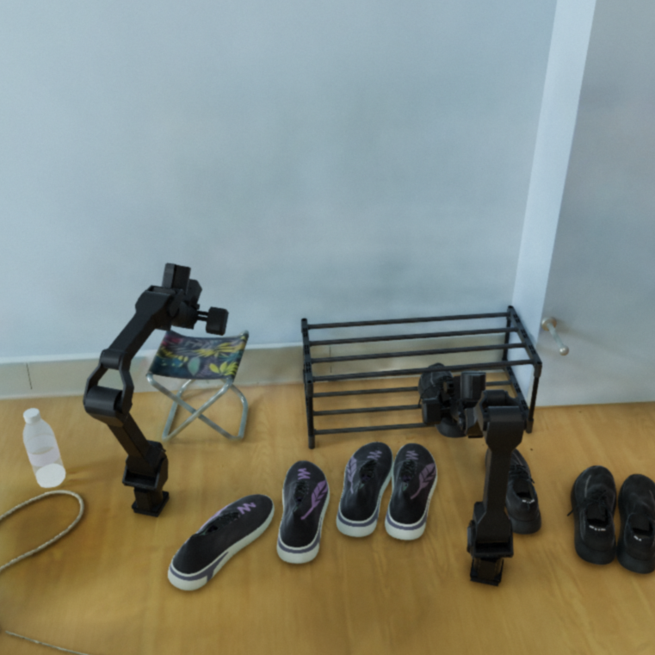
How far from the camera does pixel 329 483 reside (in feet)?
6.171

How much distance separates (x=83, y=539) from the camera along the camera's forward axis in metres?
1.755

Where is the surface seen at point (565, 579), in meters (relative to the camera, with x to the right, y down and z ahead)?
(0.503, 0.535, 1.633)

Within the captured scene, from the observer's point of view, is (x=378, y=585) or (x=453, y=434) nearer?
(x=378, y=585)

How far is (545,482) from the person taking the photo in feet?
6.131

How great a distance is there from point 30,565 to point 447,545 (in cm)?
89.4

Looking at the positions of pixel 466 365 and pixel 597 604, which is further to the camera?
pixel 466 365

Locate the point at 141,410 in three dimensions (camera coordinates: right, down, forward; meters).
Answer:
(-0.490, 0.220, 2.116)

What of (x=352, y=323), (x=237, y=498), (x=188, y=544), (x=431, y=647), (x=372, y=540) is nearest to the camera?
(x=431, y=647)

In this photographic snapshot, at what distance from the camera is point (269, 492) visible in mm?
1859

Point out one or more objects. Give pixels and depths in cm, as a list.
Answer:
- folding stool (184, 359): 195.3 cm
- translucent bottle (46, 461): 183.2 cm

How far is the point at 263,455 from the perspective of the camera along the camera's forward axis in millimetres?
1964

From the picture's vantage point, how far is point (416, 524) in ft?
5.637

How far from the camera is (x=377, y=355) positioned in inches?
76.95

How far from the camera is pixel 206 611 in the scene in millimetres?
1591

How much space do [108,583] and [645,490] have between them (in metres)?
1.212

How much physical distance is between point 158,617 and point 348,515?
0.443 meters

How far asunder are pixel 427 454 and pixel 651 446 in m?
0.586
